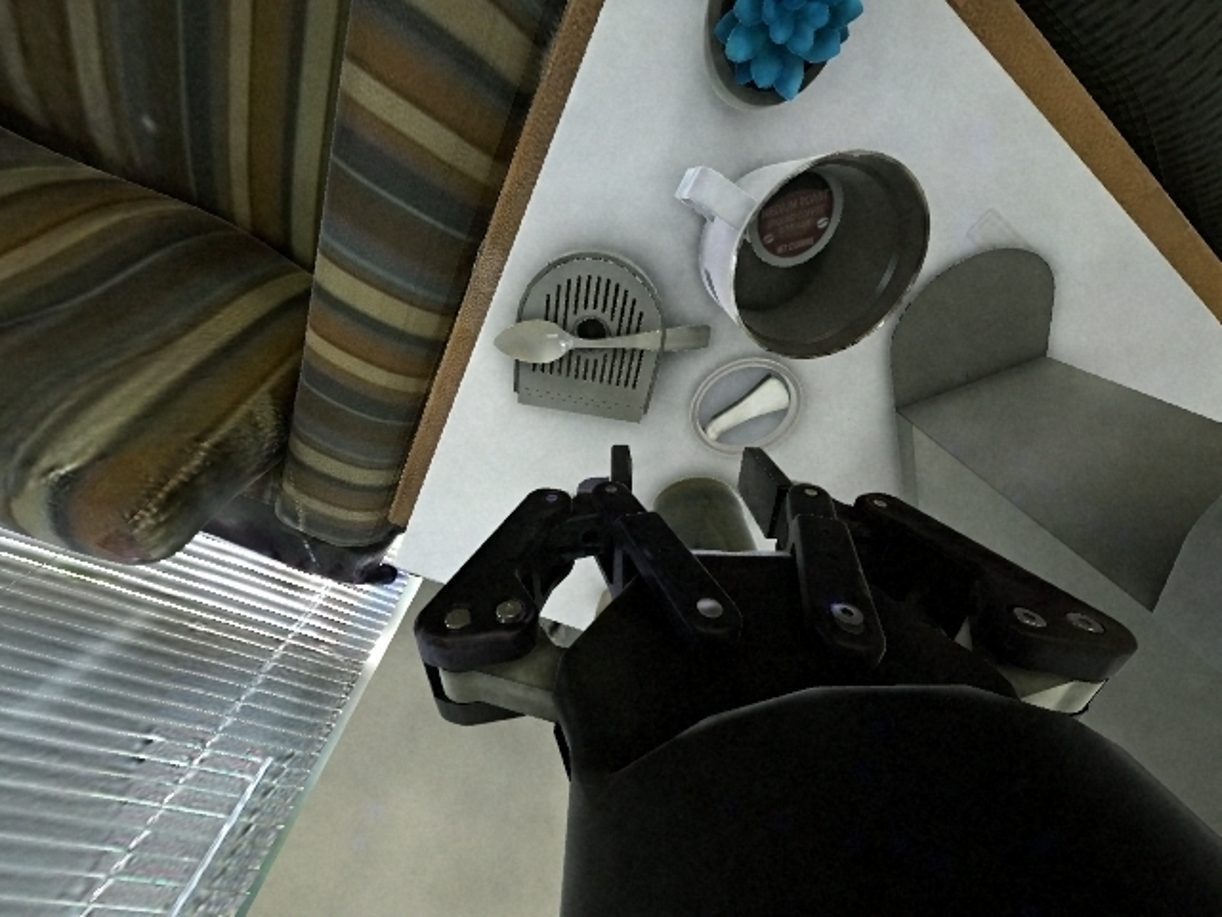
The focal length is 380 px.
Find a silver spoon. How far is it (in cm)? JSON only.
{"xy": [533, 344], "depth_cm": 27.7}
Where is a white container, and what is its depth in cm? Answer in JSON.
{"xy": [873, 262], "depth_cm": 20.9}
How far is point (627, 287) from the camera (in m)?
0.255
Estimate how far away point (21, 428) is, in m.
0.287
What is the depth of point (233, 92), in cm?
39.9
